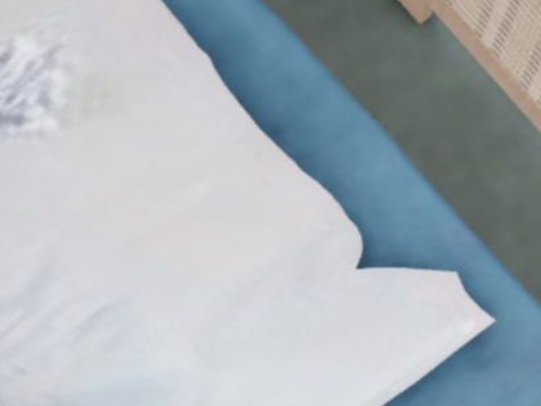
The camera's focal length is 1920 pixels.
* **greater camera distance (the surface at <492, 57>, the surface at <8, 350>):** The surface at <492, 57>
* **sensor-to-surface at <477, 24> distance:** 176.6 cm
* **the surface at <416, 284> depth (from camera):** 98.1 cm
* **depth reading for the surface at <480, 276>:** 100.6 cm
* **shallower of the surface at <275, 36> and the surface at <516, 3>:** The surface at <275, 36>
